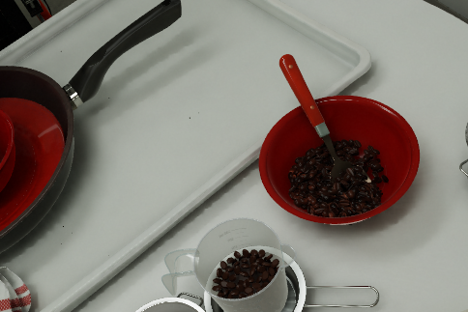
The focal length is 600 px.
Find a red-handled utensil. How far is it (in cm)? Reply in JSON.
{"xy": [288, 61], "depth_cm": 65.5}
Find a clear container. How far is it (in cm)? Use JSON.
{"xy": [236, 235], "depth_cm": 58.0}
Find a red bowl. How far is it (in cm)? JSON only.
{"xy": [289, 140], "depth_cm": 66.9}
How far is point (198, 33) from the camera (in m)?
0.859
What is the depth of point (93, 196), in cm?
72.4
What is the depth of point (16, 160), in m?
0.776
